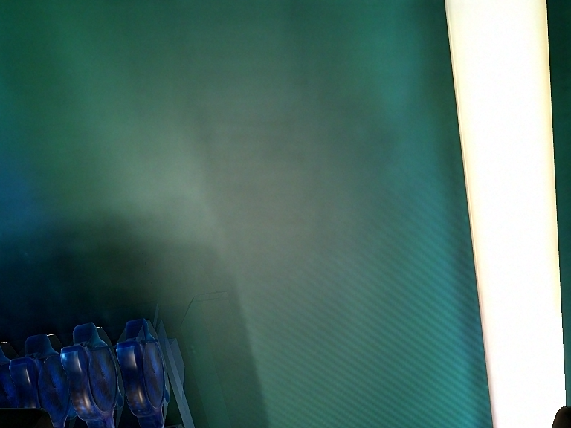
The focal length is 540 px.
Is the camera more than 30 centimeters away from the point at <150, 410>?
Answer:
No
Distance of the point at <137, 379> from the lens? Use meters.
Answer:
0.212 meters
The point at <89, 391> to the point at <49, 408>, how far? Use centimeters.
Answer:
2.4 centimeters
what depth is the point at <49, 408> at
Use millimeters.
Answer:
222 millimeters
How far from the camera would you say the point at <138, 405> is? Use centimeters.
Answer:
21.3 centimeters
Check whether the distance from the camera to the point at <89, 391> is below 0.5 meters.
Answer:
Yes
